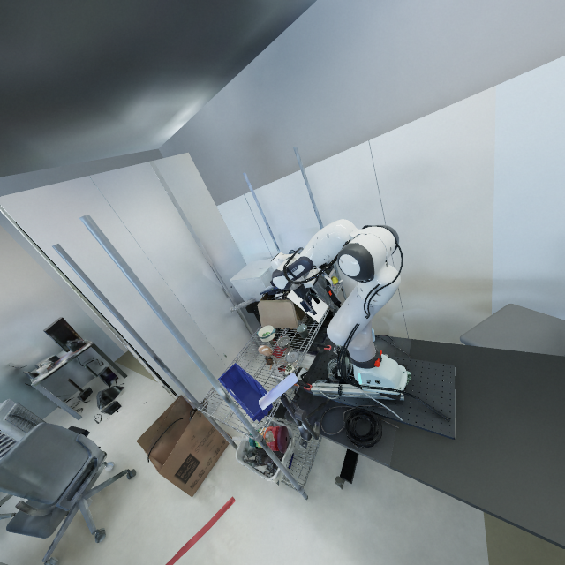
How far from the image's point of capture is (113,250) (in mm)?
656

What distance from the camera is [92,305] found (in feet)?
5.06

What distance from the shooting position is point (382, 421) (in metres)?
0.89

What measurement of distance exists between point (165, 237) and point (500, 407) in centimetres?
224.5

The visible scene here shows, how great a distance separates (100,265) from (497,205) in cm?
251.3

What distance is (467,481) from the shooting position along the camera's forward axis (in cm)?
66.5

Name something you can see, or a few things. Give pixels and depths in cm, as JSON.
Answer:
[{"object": "carton", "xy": [196, 440], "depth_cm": 166.1}, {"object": "blue plastic bin", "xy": [231, 380], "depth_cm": 137.3}]

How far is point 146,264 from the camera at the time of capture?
1.78 meters

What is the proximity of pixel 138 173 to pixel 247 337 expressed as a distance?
185.3 cm

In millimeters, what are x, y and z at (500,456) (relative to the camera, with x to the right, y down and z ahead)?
(670, 535, 681)

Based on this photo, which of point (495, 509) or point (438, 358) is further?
point (438, 358)

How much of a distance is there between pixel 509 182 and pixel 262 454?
2.19m

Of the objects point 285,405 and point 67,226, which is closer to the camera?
point 285,405

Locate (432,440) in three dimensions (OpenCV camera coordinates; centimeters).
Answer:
(52.4, 55.2, 77.9)

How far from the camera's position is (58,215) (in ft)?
4.59

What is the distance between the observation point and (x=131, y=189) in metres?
1.71

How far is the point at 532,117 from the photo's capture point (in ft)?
3.33

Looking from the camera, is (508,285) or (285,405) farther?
(508,285)
